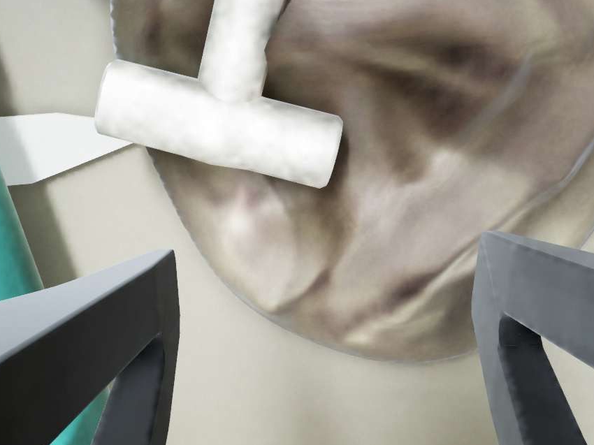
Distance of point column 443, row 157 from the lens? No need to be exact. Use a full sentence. Point column 443, row 157 has a depth from the camera of 8 inches.
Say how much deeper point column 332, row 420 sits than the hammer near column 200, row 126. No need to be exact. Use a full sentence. The depth of point column 332, row 420 minus the depth of the hammer near column 200, row 126 comes out to 3 inches.
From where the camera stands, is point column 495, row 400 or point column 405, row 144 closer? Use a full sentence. In the depth comparison of point column 495, row 400 and point column 405, row 144, the closer one is point column 495, row 400.
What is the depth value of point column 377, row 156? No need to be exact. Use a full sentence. Relative to the camera, point column 377, row 156 sits at a depth of 8 inches.
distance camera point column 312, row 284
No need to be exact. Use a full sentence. In this image, the depth of point column 312, row 284 is roughly 9 inches.
